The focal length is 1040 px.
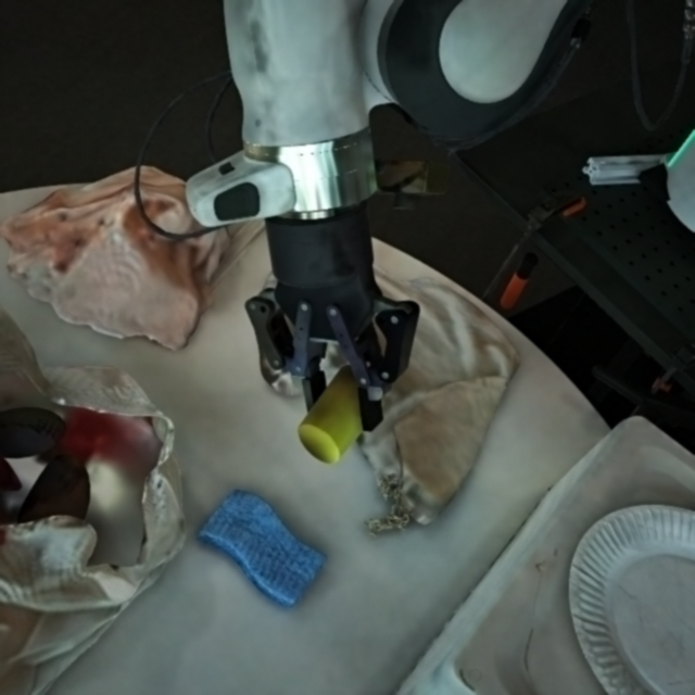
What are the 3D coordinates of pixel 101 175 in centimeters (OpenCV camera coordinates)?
(-53.5, -37.4, 225.6)

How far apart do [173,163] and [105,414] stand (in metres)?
1.442

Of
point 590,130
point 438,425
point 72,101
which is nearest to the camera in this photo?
point 438,425

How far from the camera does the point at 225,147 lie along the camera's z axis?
2433mm

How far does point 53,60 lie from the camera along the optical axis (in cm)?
244.2

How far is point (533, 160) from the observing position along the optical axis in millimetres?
1274

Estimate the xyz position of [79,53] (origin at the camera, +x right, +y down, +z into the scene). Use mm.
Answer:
(-641, -704, 2485)

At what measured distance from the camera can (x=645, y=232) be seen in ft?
4.033

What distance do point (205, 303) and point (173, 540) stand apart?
0.318m

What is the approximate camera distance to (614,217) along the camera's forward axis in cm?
123.0

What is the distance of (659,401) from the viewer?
44.44 inches

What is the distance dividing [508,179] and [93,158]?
51.39 inches

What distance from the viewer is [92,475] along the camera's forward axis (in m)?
0.955

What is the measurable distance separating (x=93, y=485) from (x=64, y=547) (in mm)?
135

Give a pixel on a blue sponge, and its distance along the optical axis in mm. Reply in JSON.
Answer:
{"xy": [293, 565], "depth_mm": 942}

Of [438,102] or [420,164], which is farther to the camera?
[420,164]

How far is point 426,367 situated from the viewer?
112.9 cm

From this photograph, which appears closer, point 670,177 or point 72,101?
point 670,177

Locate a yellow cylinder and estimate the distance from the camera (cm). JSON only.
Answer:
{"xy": [325, 438], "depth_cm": 76.4}
